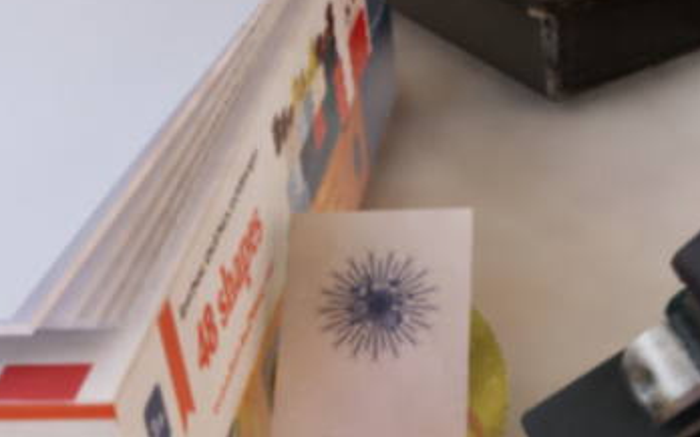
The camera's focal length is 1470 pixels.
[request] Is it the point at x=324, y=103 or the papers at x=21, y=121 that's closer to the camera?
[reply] The papers at x=21, y=121 is closest.
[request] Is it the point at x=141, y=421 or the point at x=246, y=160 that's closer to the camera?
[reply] The point at x=141, y=421 is closest.
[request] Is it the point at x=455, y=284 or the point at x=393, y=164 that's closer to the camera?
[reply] The point at x=455, y=284 is closest.
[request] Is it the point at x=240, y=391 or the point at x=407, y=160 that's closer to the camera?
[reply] The point at x=240, y=391 is closest.
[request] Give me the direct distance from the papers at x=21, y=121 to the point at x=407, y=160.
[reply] roughly 24.3 centimetres
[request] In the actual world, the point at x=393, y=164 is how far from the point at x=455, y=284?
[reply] approx 20.3 centimetres
